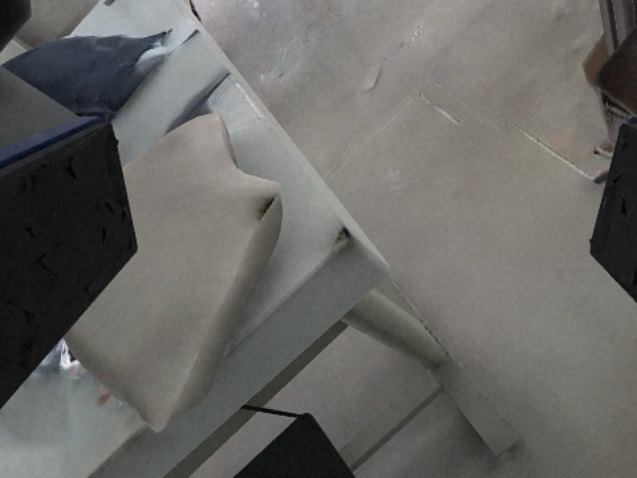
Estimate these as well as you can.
camera range to pixel (x=65, y=393) (centimetres): 28
true distance pixel (x=118, y=329) to pixel (x=64, y=268) (centimetres): 13
range to pixel (x=179, y=420) (centimetres): 23
distance from camera to pixel (x=118, y=329) (centimetres): 19
deeper object, pixel (x=219, y=323) vs pixel (x=73, y=211): pixel (x=219, y=323)
distance camera to pixel (x=64, y=268) (centimetres): 7
sensor-to-pixel (x=60, y=190) distance (centimetres): 7
Euclidean pixel (x=219, y=323)–pixel (x=179, y=420) (centimetres): 8
